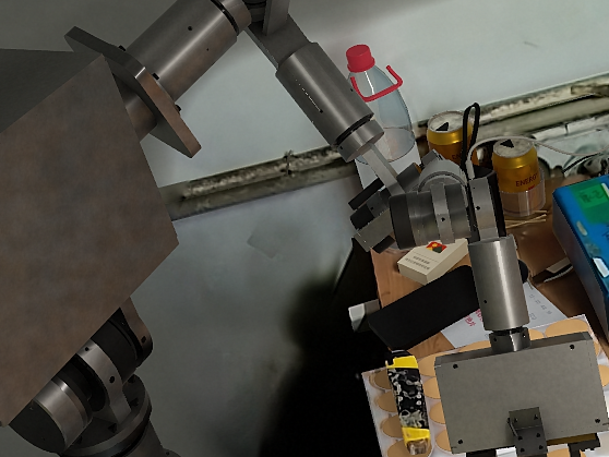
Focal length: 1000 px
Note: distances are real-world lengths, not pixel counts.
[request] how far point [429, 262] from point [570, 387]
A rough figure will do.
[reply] roughly 53 centimetres
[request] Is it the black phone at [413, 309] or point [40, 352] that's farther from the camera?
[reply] the black phone at [413, 309]
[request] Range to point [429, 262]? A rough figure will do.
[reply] roughly 141 centimetres
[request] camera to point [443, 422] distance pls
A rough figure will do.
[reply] roughly 113 centimetres
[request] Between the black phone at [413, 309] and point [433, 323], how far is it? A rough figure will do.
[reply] roughly 4 centimetres
